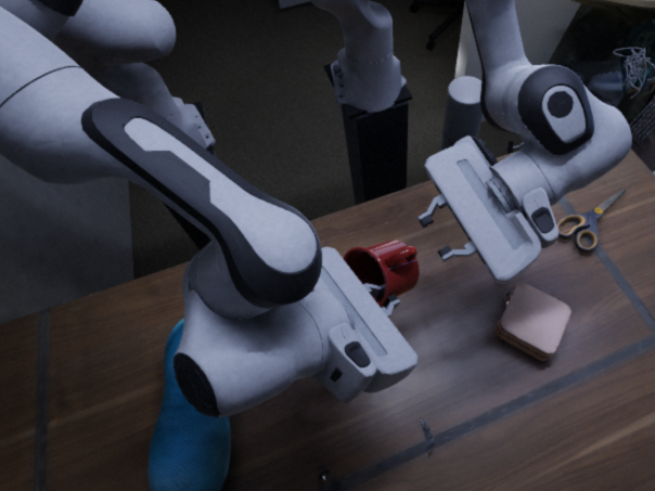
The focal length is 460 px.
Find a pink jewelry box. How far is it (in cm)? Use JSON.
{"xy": [538, 330], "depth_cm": 77.3}
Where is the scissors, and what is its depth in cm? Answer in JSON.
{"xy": [588, 223], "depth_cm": 91.9}
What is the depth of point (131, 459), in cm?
73.1
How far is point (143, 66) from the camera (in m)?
0.908
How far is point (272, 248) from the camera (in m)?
0.413
